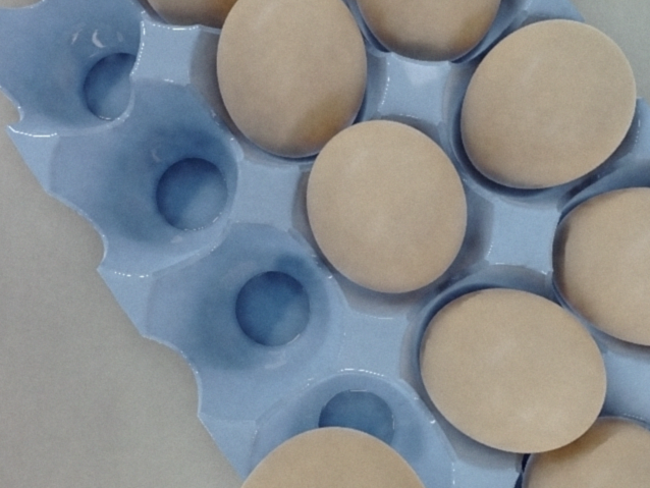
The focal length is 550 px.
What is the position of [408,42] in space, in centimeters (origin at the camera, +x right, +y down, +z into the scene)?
(2.3, -5.5, 15.0)

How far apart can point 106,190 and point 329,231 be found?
78 mm

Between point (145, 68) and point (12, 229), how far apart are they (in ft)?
0.264

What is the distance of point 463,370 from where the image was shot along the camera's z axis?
13.0 cm

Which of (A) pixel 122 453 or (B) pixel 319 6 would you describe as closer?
(B) pixel 319 6

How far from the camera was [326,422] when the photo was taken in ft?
0.577

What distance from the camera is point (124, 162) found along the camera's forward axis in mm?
175

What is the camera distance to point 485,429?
0.422ft

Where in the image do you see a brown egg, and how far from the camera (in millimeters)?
(556,98), 125 millimeters

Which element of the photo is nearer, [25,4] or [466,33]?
[466,33]

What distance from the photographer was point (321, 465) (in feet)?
0.298

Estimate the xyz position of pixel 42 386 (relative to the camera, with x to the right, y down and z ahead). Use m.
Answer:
(-0.093, 0.047, 0.186)

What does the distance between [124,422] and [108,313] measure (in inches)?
1.42

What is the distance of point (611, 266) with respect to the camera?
0.428ft

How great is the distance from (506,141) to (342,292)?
0.187 ft

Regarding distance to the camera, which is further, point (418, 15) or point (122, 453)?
point (122, 453)

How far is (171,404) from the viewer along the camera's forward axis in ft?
0.601

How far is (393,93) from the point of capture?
0.144 meters
